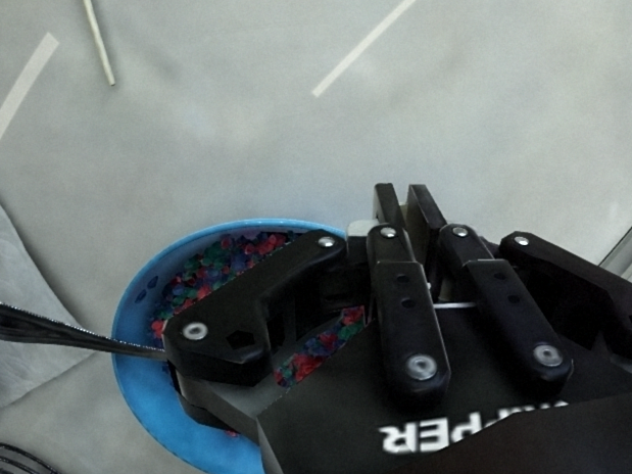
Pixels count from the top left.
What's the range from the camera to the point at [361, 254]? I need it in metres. 0.127 m
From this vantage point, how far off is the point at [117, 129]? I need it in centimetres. 23.6 cm
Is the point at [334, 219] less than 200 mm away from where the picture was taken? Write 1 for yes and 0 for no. 0
